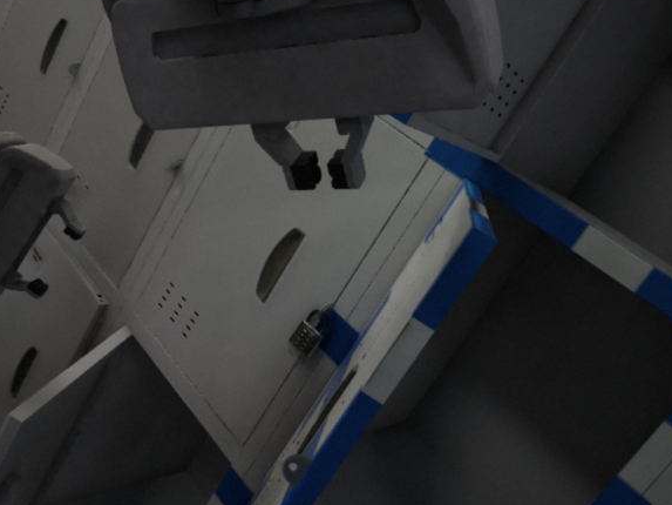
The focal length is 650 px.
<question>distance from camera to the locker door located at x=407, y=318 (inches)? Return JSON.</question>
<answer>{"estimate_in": 18}</answer>
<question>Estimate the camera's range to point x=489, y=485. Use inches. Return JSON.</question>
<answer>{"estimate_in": 43}</answer>
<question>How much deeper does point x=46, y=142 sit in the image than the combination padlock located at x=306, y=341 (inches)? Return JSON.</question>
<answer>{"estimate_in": 15}</answer>
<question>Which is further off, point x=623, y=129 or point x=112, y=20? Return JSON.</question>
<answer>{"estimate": "point x=623, y=129"}</answer>
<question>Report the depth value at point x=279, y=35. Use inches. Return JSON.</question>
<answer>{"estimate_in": 12}</answer>
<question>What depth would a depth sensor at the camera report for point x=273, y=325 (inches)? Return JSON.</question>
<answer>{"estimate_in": 34}</answer>
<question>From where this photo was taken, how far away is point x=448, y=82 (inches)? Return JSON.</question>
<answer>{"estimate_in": 12}</answer>
